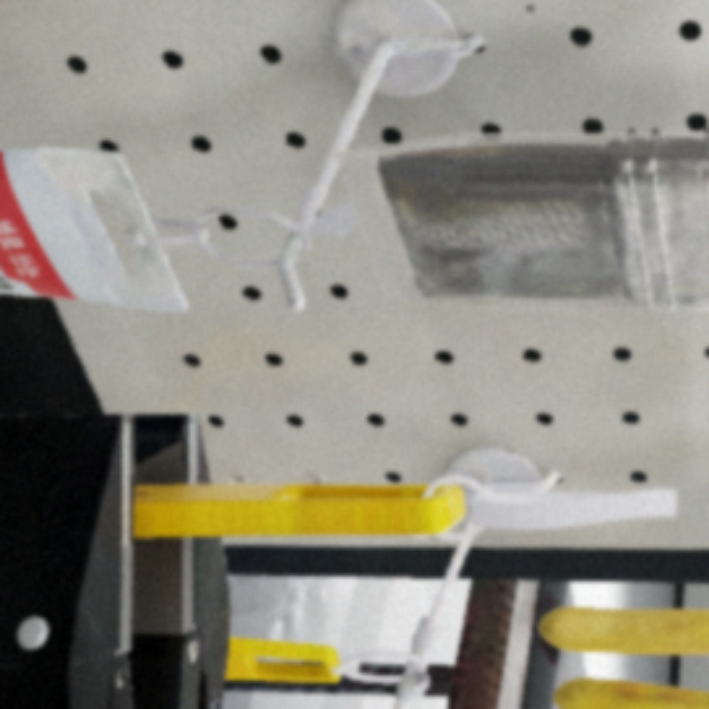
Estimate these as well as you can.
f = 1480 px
please estimate depth for point <11, 705>
Answer in a sentence.
=> It's roughly 0.227 m from the lens.
Find the distance between the paint brush at <493, 233> and point <134, 652>. Answer in a sentence.
=> They're about 0.121 m apart.
Tell me by how much point <361, 136> is farther from the camera than the paint brush at <493, 233>. Tell me briefly.
=> Roughly 0.099 m.
